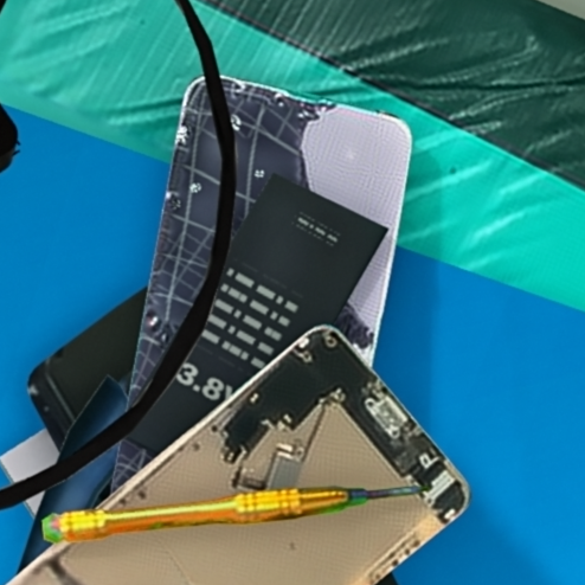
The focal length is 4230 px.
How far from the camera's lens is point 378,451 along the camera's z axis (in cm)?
132.1

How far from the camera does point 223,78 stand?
1.380m

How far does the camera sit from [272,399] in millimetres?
1318

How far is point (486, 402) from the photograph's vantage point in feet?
4.535

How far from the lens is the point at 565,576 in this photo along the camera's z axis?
4.502ft

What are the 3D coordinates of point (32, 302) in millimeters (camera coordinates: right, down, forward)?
(-85, 3, 1382)

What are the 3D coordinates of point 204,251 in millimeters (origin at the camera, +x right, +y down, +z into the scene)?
(-28, -13, 1356)

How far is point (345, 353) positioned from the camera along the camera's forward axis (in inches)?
52.01

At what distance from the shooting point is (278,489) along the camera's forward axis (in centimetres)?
131.2

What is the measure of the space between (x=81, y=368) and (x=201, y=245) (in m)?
0.056

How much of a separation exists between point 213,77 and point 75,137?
0.362 meters

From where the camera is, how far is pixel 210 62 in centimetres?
103.4

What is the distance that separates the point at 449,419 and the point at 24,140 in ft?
0.548

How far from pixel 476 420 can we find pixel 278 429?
0.295 ft
